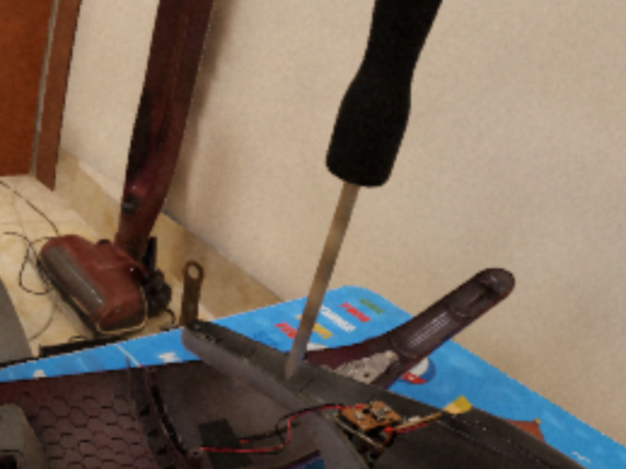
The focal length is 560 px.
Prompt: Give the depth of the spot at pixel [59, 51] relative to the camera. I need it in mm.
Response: 1125

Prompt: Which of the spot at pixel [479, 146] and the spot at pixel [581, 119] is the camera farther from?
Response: spot at pixel [479, 146]

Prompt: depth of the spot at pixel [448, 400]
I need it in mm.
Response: 435

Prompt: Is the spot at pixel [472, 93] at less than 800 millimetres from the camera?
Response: Yes.

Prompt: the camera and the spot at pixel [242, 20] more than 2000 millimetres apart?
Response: No.

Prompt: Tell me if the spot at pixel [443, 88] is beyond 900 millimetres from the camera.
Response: No.

